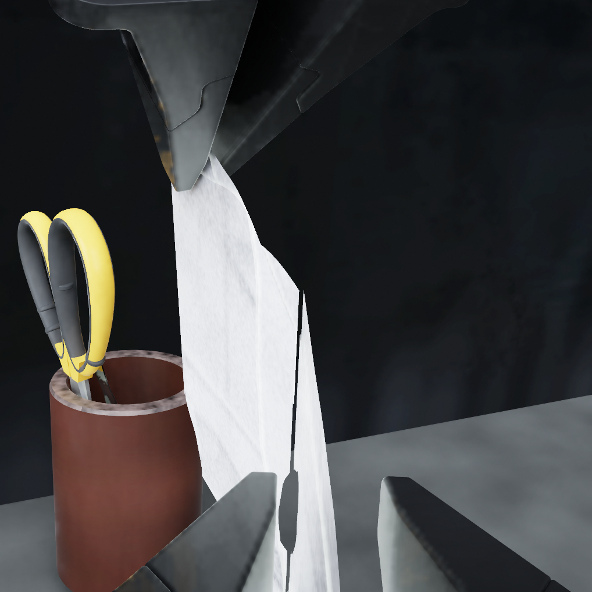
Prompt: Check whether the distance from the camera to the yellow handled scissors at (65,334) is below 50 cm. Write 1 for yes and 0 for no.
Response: 1

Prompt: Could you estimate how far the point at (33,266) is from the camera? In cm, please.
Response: That's 35.6 cm.

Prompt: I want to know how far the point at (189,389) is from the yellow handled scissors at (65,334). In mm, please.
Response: Straight line: 144 mm.

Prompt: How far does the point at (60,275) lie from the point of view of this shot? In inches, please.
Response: The depth is 12.8 in.

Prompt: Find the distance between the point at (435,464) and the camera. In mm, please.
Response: About 529 mm.

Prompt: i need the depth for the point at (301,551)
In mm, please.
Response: It's roughly 149 mm from the lens.

